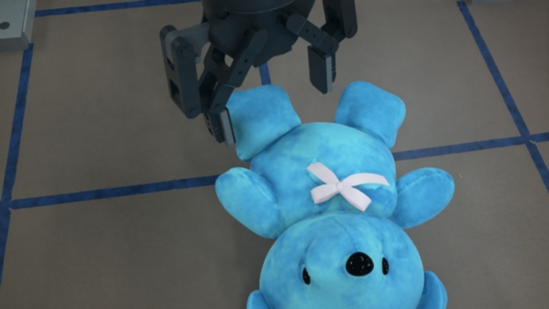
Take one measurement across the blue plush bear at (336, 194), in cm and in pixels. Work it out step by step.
True size ≈ 17.3 cm
Endpoints: (217, 194), (453, 194)
Size in pixels = 453 - 217 = 236 px
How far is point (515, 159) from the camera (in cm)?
49.4
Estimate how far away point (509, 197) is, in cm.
47.2
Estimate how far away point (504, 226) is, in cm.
45.6
